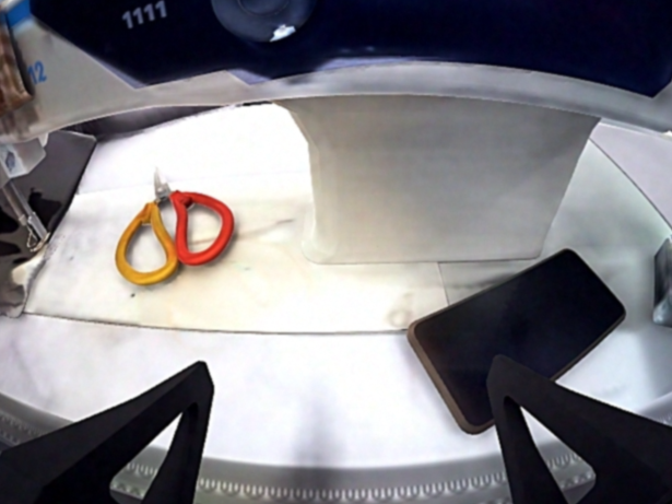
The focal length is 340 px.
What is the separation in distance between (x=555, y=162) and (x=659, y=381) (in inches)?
6.91

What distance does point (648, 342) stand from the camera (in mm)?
167

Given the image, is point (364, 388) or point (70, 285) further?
point (70, 285)

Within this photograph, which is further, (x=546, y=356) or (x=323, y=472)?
(x=546, y=356)

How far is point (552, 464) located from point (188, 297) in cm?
25.1

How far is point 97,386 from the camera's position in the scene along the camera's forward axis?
0.554 ft

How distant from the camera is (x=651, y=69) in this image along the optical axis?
0.279ft

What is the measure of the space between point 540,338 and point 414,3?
0.190 meters

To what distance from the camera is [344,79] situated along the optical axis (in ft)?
0.390

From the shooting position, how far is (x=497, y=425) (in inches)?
3.69

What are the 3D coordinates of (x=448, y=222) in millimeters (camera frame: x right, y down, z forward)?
(74, -19, 212)

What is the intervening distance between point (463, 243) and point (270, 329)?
0.470ft

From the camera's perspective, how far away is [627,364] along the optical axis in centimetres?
15.9

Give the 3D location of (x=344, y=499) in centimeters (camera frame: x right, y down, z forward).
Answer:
(0.4, 11.8, 13.0)

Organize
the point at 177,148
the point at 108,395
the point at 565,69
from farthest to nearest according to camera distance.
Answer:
the point at 177,148 > the point at 108,395 > the point at 565,69

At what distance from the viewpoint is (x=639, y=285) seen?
20.3 cm

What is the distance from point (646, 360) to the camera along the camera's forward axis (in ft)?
0.518
